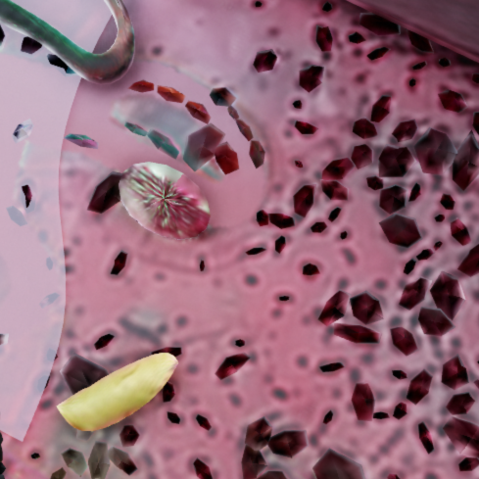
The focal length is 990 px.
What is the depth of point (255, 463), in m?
0.23
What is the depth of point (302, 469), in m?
0.23
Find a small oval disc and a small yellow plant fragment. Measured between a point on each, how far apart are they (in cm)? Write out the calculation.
Small oval disc: at (167, 192), depth ≈ 24.8 cm
Small yellow plant fragment: at (129, 397), depth ≈ 23.4 cm
Gap across the image ≈ 4.9 cm
Depth gap = 24.8 - 23.4 = 1.4 cm
Straight-line distance = √(gap across the image² + depth gap²) = √(4.9² + 1.4²) = 5.1 cm
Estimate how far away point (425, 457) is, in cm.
23.3
